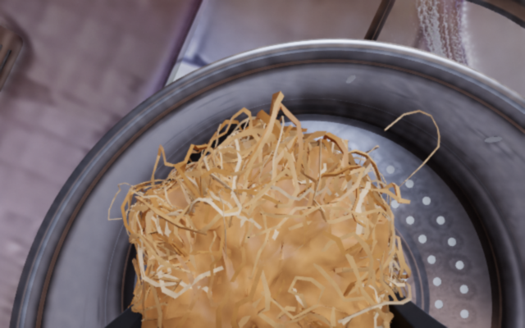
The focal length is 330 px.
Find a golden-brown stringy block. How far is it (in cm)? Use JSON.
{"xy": [265, 216], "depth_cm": 8.3}
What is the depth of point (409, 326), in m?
0.075
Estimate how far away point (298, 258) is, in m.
0.080
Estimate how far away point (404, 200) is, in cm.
7.8
